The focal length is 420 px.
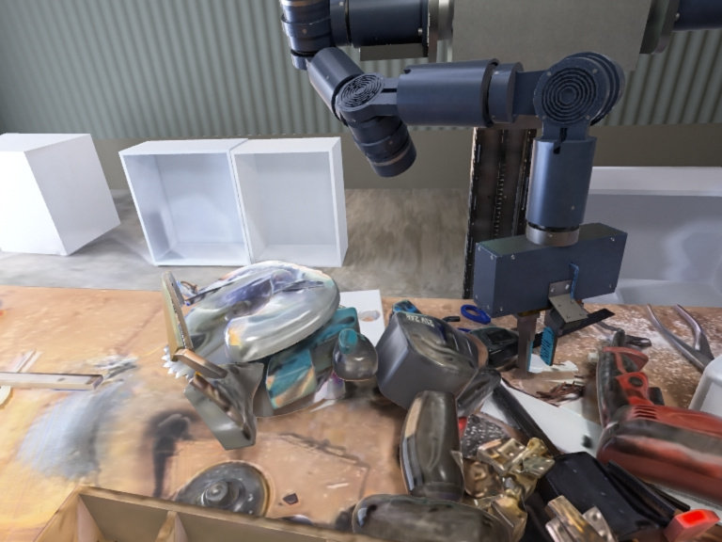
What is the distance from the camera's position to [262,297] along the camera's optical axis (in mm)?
483

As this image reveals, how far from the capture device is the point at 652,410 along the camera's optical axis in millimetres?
414

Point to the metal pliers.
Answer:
(703,352)

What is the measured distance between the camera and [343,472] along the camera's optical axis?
1.461 feet

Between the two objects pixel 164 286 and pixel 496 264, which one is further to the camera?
pixel 164 286

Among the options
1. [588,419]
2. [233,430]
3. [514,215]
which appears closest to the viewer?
[233,430]

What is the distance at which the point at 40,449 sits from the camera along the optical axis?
492 mm

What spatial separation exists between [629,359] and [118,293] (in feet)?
2.797

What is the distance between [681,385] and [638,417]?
18.0cm

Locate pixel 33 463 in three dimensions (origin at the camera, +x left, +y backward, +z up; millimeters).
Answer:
(372, -475, -218)

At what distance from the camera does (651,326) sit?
0.638 meters

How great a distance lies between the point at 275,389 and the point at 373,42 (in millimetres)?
624

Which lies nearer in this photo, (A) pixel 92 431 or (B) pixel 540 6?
(A) pixel 92 431

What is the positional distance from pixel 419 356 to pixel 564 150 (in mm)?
239

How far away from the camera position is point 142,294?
2.641 ft

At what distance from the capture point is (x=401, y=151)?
2.034 feet

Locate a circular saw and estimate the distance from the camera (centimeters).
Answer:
(235, 356), 38.3 centimeters

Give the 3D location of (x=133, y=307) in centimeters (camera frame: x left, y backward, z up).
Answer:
(41.4, -76.4, -6.6)

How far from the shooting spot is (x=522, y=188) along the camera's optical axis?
1.030 metres
